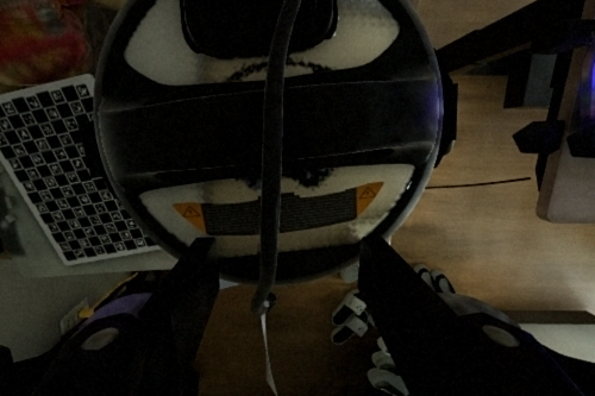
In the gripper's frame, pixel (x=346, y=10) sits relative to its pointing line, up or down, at 12.2 cm up.
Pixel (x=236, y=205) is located 7.9 cm from the end effector's fingertips.
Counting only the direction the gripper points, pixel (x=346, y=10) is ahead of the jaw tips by 7.7 cm.
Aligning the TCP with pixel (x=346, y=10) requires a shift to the right.
